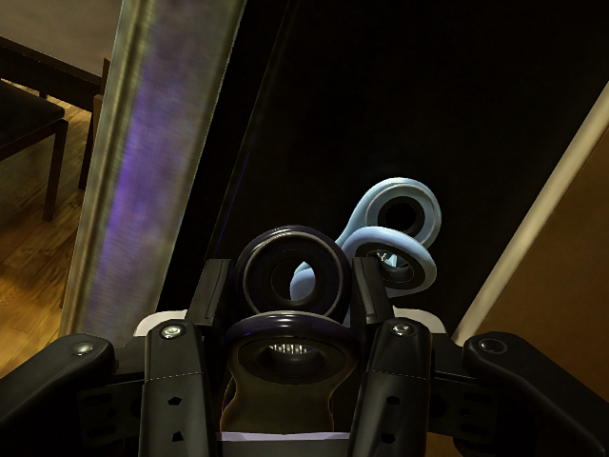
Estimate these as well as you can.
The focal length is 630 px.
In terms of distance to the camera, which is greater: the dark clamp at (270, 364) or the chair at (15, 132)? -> The chair.
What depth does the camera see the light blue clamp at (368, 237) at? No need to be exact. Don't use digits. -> Twenty-two centimetres.
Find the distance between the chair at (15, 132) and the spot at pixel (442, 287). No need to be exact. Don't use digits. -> One hundred eighty-nine centimetres.
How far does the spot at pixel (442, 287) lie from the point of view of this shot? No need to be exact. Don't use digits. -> Twenty-seven centimetres.
